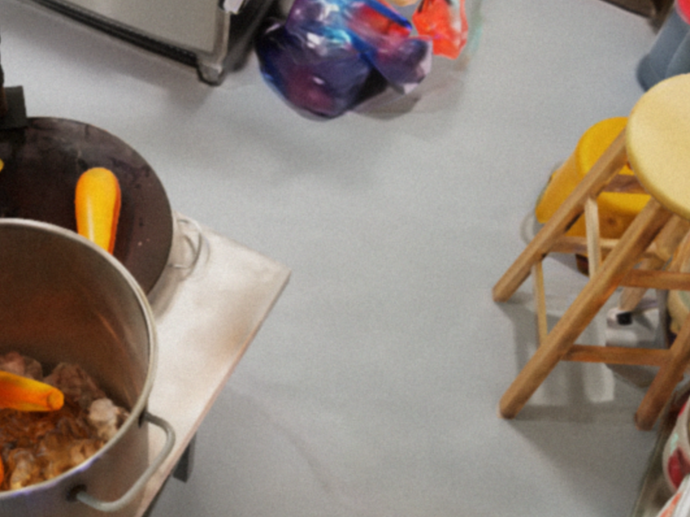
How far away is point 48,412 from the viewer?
129.3 cm

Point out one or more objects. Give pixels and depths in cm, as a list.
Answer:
- whole orange carrot (95, 186): 145.7 cm

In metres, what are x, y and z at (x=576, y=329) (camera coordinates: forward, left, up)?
(2.042, -0.399, -0.125)

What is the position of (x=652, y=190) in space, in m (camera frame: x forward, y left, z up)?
(1.757, -0.451, 0.098)

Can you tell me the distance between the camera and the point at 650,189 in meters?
1.759

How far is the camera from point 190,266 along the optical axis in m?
1.495

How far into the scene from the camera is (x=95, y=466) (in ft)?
3.518

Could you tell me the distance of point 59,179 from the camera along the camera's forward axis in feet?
4.975

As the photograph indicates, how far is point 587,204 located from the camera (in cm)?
205.3

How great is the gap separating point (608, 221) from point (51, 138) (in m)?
1.249

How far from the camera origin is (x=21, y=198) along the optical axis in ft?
4.896

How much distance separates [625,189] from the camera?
205.1 cm
